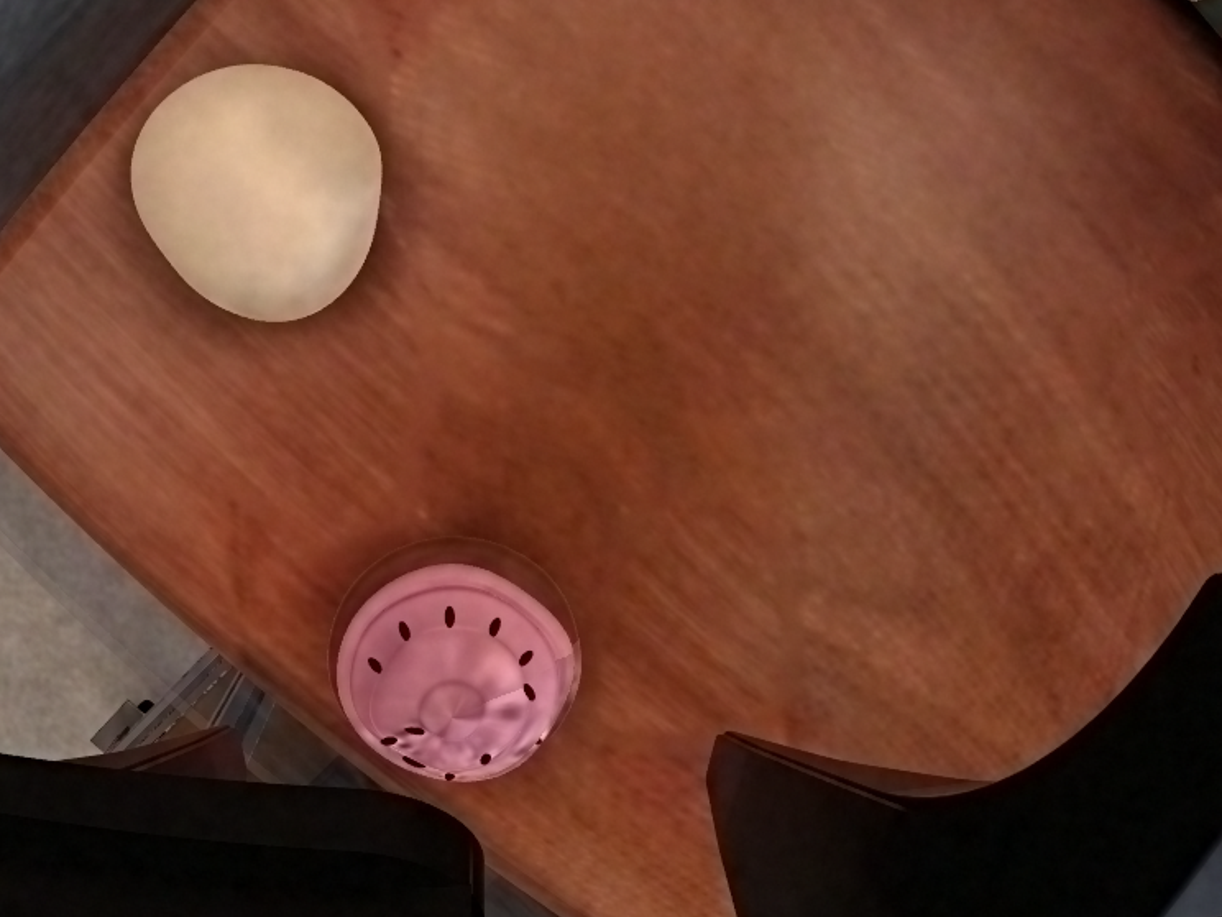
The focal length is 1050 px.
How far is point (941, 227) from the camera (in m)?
0.23
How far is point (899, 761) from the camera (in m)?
0.23
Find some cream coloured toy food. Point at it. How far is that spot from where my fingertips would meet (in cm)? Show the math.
Where the fingertips would meet: at (477, 758), depth ≈ 15.0 cm
Cream coloured toy food: at (276, 147), depth ≈ 19.0 cm
Forward = object depth − fingertip depth = 19.0 − 15.0 = 4.0 cm
Right of the fingertips ≈ -3.7 cm
Down from the fingertips ≈ -9.8 cm
Total distance = √(forward² + right² + down²) = √(4.0² + (-3.7)² + (-9.8)²) = 11.2 cm
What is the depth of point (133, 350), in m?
0.23
